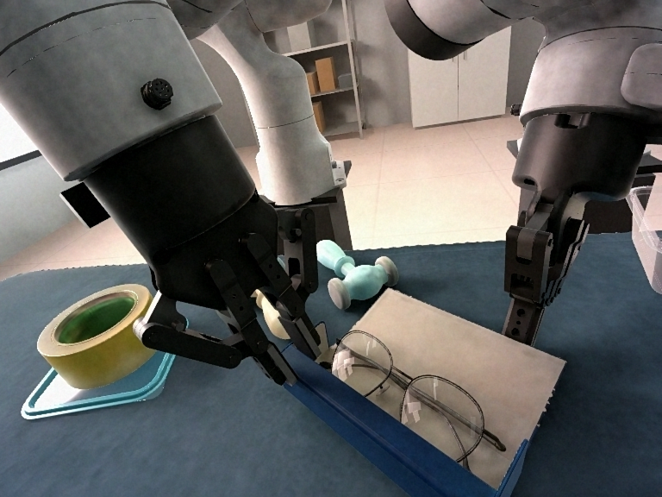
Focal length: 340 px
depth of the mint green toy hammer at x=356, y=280 Estimated at 36.6 cm.
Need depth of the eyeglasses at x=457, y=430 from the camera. Its depth is about 21.0 cm.
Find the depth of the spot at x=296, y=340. Its depth is about 25.3 cm.
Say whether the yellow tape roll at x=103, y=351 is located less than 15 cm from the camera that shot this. No.
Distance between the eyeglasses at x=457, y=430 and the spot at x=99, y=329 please About 39.4 cm.
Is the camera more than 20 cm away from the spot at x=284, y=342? Yes.
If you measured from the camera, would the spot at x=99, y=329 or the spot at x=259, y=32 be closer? The spot at x=99, y=329 is closest.
